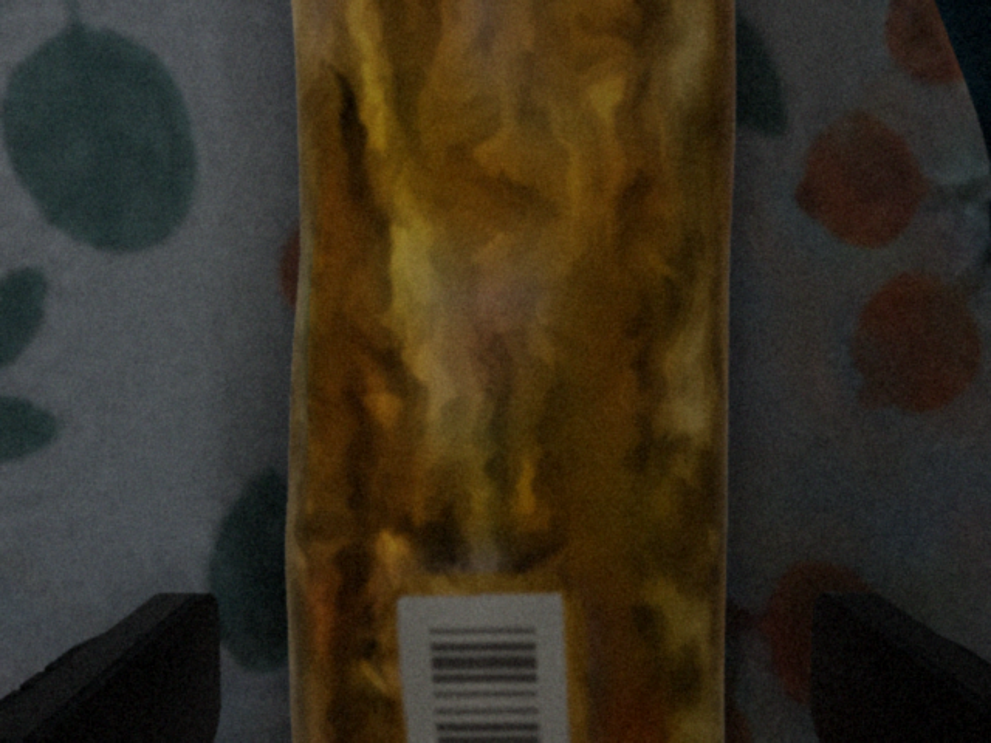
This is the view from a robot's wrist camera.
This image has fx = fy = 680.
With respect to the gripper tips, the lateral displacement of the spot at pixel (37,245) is 0.080m left.
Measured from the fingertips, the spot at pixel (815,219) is 0.084m away.
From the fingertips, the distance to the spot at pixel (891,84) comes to 0.109m.
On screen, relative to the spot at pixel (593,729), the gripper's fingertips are higher.
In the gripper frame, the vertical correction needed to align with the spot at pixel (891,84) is 0.087m up.
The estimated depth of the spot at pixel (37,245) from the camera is 0.114m.
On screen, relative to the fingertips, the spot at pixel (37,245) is higher.
